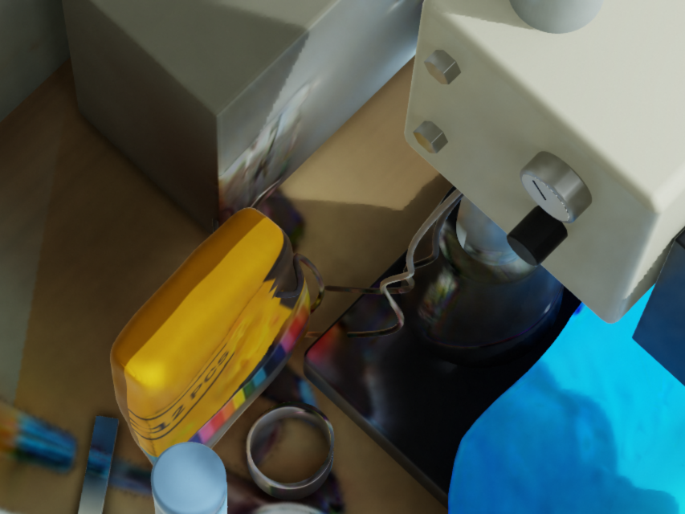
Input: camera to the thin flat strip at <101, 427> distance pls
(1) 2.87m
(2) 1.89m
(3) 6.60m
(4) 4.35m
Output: 1
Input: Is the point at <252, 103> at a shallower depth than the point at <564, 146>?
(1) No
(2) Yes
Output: 1
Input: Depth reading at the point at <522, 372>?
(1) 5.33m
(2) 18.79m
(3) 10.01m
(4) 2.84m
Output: 4
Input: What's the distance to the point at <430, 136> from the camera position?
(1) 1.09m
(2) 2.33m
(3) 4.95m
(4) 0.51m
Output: 2
